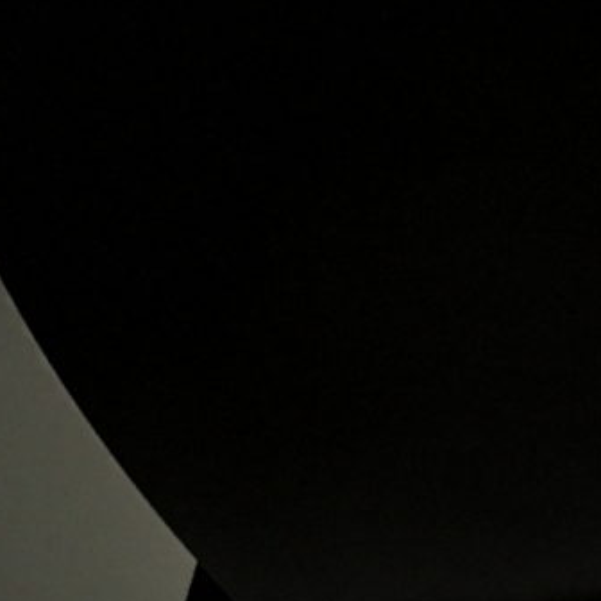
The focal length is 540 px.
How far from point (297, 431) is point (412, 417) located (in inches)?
8.99

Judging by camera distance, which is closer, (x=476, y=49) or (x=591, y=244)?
(x=476, y=49)

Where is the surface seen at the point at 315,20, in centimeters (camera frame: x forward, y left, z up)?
(62.1, -0.5, 35.4)

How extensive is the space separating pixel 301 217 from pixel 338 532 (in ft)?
2.618

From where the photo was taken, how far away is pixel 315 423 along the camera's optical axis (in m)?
1.002

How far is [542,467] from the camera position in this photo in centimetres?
95.7

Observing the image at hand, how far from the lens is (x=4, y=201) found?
86.8 centimetres

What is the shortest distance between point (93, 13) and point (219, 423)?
77.2 cm

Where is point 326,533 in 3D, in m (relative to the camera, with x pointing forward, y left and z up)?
(1.214, -0.049, -0.561)

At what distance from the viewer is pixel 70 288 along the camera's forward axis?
0.944 m

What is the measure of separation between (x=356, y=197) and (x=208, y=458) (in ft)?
2.239

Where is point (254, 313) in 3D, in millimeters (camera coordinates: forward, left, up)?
(889, 76, -22)

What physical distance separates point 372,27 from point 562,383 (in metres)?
0.650

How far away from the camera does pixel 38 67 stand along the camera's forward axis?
72.2 centimetres

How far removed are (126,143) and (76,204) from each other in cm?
15.2

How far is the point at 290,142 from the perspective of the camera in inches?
28.27

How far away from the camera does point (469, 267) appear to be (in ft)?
2.496

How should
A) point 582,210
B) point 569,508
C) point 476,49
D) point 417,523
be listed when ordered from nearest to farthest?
1. point 476,49
2. point 582,210
3. point 569,508
4. point 417,523

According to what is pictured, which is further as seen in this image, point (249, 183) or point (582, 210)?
point (249, 183)

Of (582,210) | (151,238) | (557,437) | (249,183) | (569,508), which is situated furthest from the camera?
(569,508)

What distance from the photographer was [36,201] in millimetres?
855

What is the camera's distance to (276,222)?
0.790m

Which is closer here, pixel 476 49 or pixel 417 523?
pixel 476 49
